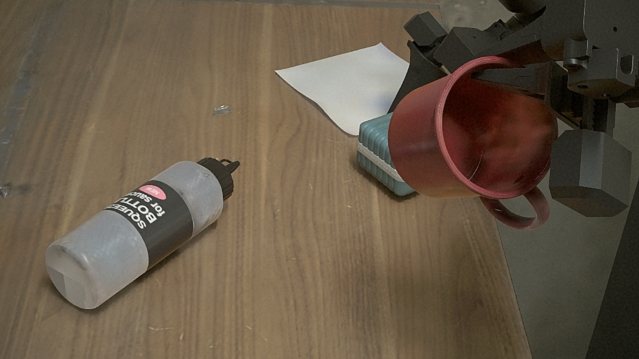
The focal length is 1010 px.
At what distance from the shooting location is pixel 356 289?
0.856 m

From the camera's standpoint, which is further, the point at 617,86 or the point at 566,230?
the point at 566,230

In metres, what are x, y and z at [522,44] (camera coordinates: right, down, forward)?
(0.127, -0.084, 0.634)

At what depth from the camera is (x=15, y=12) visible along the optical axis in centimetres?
122.9

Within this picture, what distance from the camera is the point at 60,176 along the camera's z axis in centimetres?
96.2

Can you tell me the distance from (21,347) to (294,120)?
0.400 metres

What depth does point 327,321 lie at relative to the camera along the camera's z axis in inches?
32.37

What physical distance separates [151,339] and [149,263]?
0.067 metres

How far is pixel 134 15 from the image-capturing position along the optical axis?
124.0cm

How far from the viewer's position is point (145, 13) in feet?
4.089

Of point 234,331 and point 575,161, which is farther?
point 234,331

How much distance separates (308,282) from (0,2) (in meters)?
0.623

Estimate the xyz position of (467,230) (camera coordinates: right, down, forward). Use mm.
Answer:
(135, 47, 931)

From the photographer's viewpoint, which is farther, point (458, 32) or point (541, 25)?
point (458, 32)

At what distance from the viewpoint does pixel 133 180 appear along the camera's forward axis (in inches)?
37.95

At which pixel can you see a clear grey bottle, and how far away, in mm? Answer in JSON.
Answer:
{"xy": [110, 268], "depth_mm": 791}

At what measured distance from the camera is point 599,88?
1.775 feet

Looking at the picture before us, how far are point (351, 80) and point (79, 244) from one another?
0.445m
